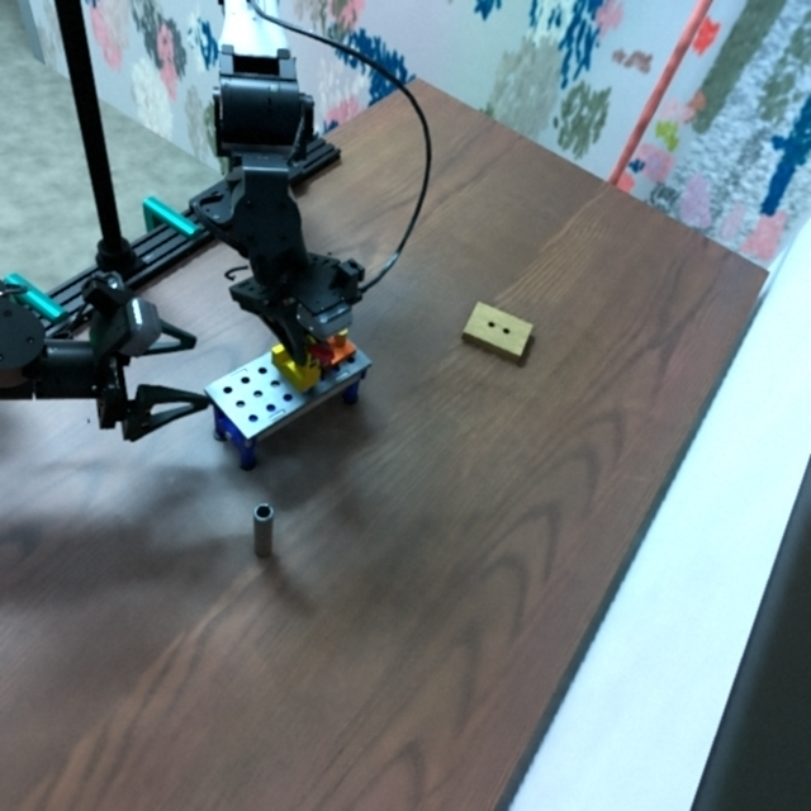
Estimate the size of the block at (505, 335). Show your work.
Physical size ≈ 9.1 cm
Edges: (469, 320), (525, 344)
Apparent size = sqrt((525 - 469)^2 + (344 - 320)^2) = 61 px
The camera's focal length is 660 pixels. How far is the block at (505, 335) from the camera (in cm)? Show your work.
Depth = focal length * physical size / apparent size = 660 * 9.1 / 61 = 98.5 cm
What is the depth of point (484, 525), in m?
0.82
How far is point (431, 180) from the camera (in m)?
1.20
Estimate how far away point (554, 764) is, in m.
0.61
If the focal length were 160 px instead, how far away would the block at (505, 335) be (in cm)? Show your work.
Depth = focal length * physical size / apparent size = 160 * 9.1 / 61 = 23.9 cm
